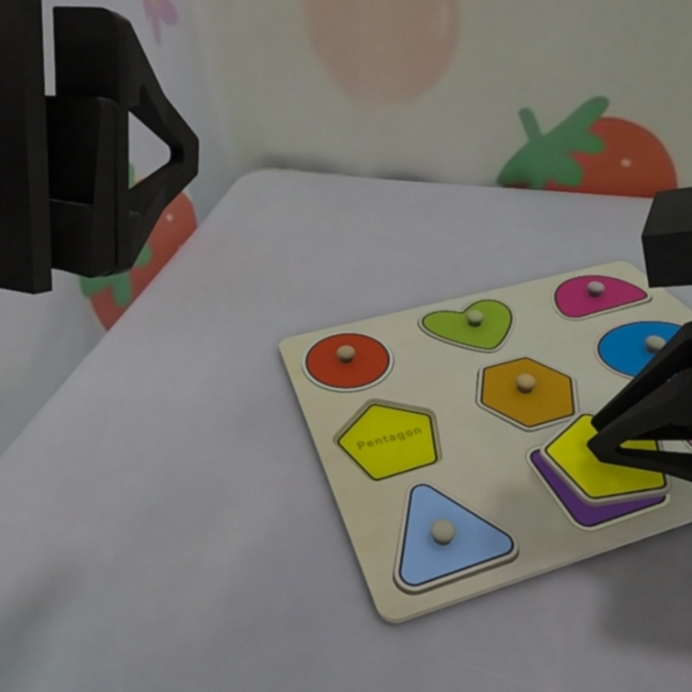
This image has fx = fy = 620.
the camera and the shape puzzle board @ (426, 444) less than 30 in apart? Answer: Yes.
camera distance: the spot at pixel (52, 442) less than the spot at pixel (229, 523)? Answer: No.
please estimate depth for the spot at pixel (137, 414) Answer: From the viewpoint of this photo, the spot at pixel (137, 414) is 16.7 in away.
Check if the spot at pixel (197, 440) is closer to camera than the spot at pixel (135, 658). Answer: No.
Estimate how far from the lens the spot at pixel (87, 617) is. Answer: The distance from the camera to the spot at pixel (87, 617) is 12.4 in.
